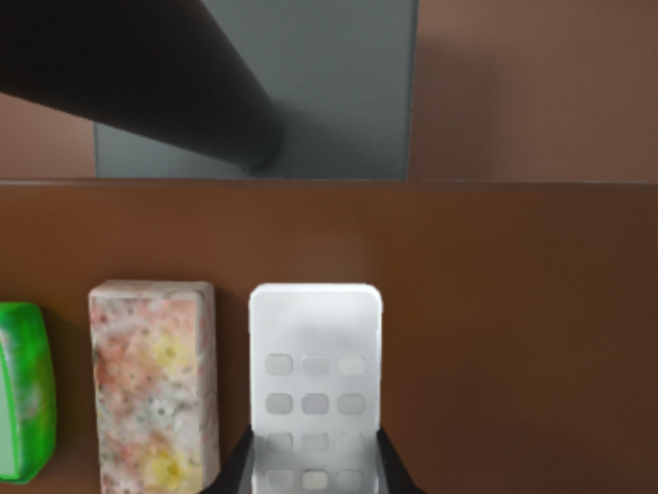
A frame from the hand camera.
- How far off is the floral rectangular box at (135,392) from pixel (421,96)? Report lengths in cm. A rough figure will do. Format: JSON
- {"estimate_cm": 89}
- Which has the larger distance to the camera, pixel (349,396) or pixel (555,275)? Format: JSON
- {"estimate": "pixel (555,275)"}
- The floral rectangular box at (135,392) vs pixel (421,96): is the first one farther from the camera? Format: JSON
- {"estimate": false}
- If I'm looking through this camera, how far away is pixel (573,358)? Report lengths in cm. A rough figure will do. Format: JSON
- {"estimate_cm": 18}
